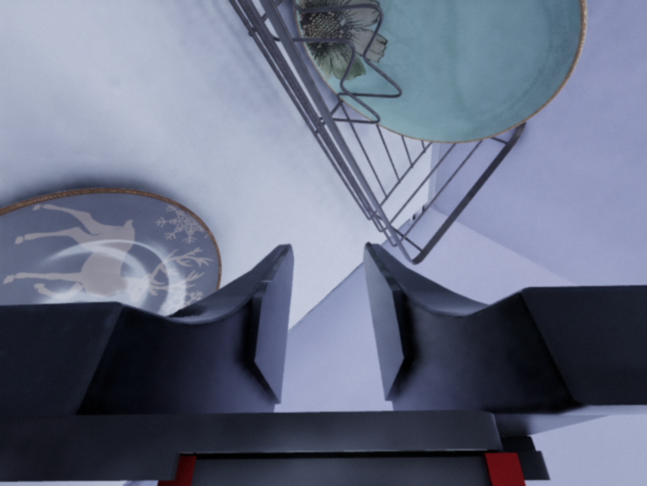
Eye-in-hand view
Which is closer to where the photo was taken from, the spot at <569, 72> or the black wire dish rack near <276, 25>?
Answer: the black wire dish rack near <276, 25>
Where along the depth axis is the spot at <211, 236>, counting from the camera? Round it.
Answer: roughly 0.31 meters
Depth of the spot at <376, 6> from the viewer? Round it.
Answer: roughly 0.22 meters
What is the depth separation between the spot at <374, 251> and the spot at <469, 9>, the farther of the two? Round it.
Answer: roughly 0.08 meters
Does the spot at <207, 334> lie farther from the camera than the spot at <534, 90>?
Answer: no
